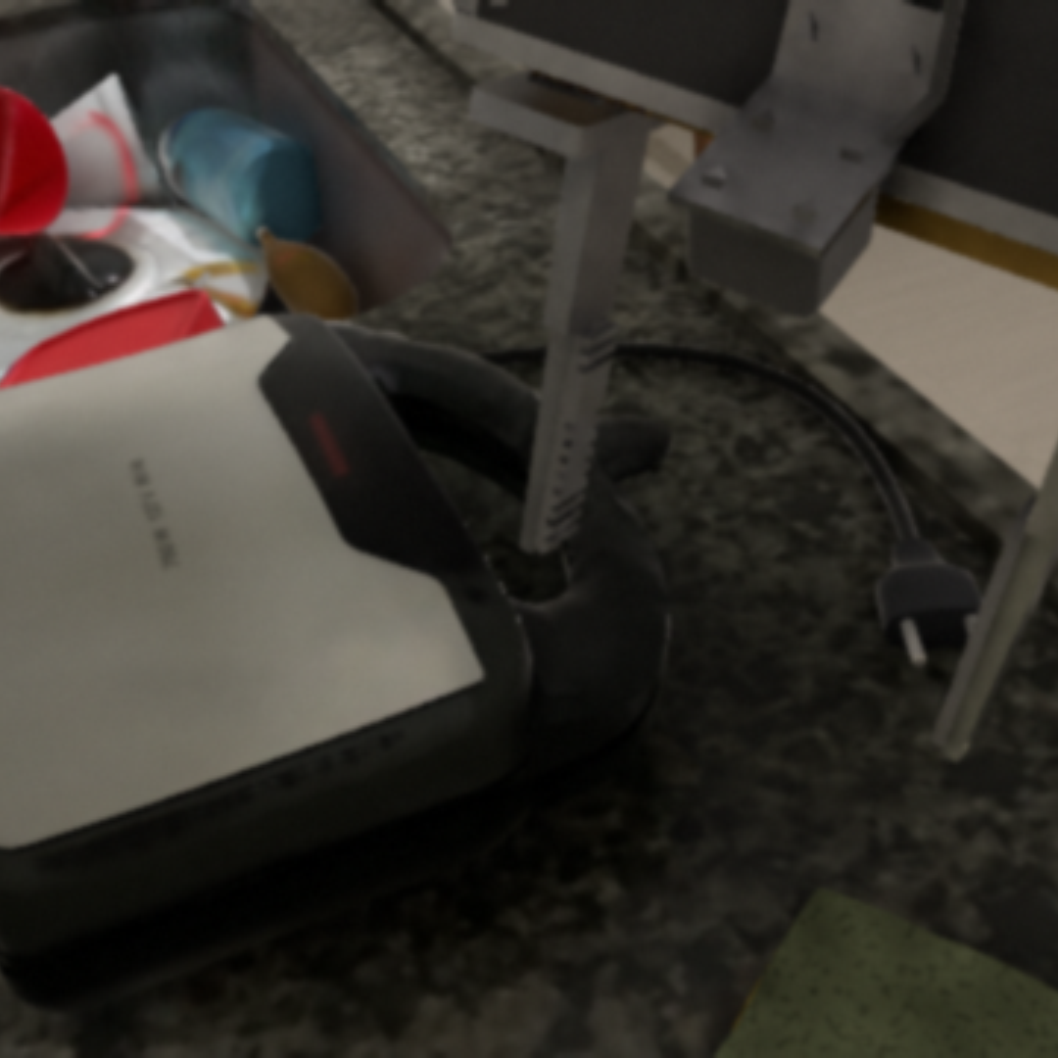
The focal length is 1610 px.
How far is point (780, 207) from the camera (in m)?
0.248
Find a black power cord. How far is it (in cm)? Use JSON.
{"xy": [930, 601], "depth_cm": 48.4}
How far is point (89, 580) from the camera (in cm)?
42.3
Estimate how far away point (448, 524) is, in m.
0.432
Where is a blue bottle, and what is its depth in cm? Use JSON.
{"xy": [280, 195], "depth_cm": 93.0}
